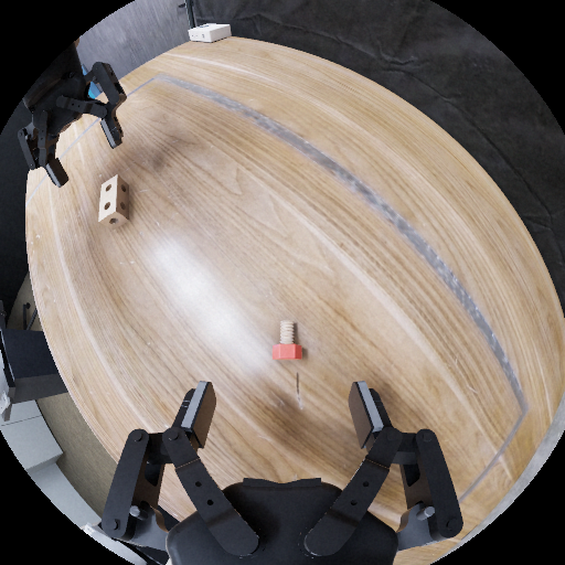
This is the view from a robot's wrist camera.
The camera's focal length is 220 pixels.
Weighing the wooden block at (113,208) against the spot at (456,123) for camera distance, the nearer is the wooden block at (113,208).
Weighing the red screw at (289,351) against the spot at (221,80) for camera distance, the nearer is the red screw at (289,351).
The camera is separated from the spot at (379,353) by 7.5 in.
